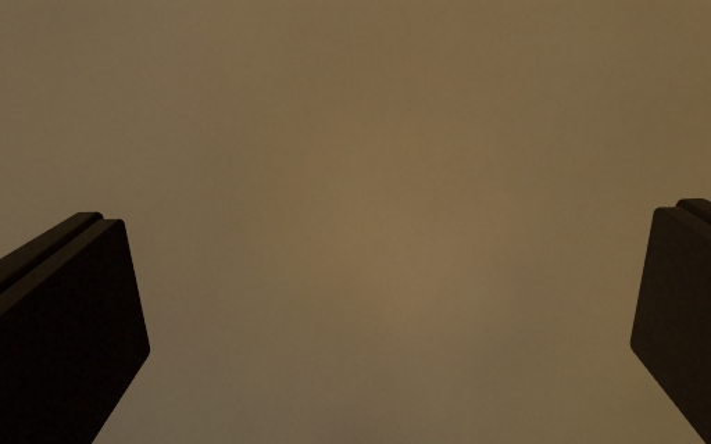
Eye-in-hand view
### Is the spot at column 650, row 74 further back in the scene than the spot at column 681, row 430? True or false?
False

### Tell me the distance between the spot at column 581, row 182 and the spot at column 39, row 115. (Unit: centimeters) Roughly is fine.
20 cm

### If I'm looking through this camera, how far away is the spot at column 178, row 391, in centimeters? Roughly is fine.
18 cm

### Is the spot at column 442, row 414 further away from the camera than the spot at column 39, row 115? True or false?
True

### which is nearer, the spot at column 581, row 182 or the spot at column 142, row 46
The spot at column 142, row 46

